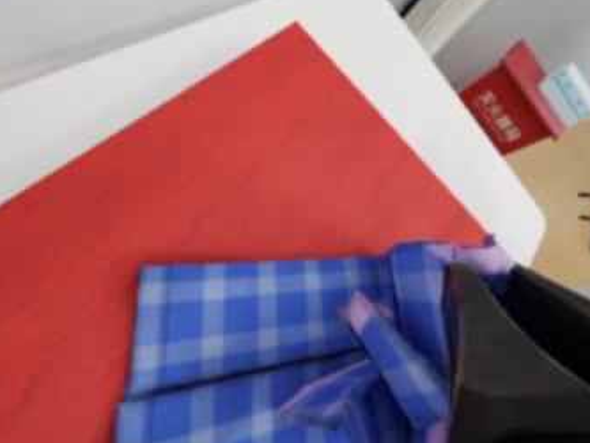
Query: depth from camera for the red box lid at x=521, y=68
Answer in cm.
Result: 93.2
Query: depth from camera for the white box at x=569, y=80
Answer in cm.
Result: 86.2
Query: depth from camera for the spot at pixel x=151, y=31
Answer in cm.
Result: 38.4
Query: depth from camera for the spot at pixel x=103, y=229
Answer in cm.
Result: 24.7
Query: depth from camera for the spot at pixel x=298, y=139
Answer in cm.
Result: 31.1
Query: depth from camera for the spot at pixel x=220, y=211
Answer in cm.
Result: 27.4
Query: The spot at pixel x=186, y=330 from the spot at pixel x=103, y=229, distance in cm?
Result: 9.1
